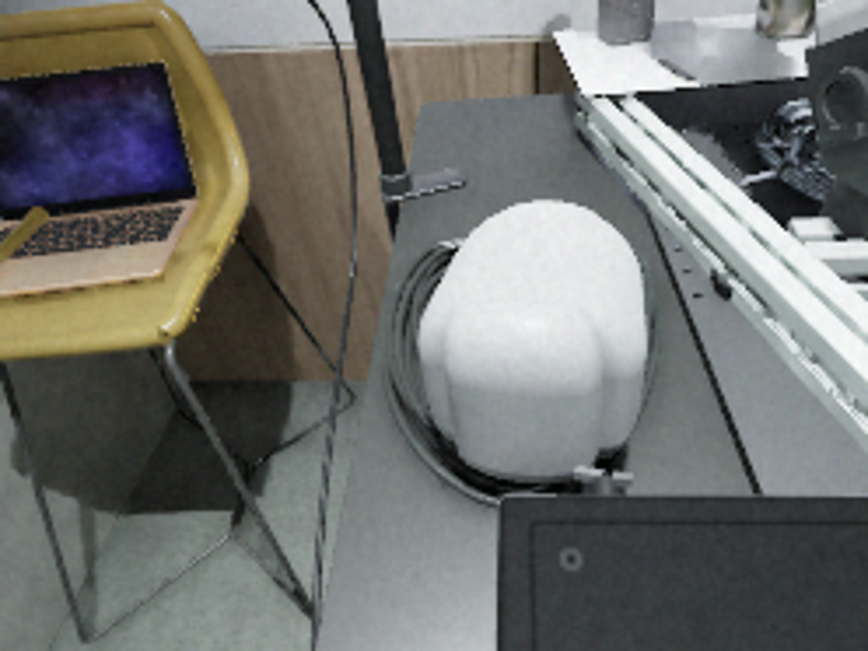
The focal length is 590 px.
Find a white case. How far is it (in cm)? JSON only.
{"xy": [551, 309], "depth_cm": 22.8}
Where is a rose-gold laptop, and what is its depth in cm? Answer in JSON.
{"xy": [113, 145], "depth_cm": 90.3}
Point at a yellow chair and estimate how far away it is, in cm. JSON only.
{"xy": [166, 33], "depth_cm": 86.2}
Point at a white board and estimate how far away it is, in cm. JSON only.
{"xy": [596, 68], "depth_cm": 56.9}
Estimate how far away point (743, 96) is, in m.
0.630
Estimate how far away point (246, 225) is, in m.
1.261
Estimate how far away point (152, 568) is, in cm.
125.3
